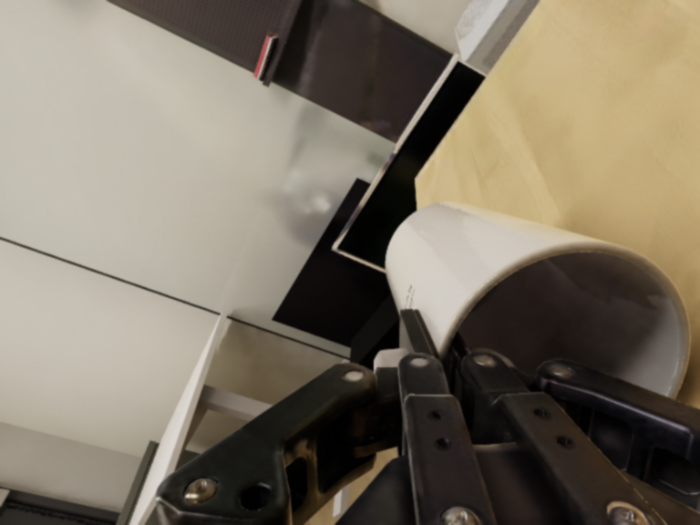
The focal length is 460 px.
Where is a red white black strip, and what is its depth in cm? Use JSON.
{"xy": [270, 41], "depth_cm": 127.4}
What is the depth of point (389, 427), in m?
0.120
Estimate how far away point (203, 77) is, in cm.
141.0
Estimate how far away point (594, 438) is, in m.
0.120
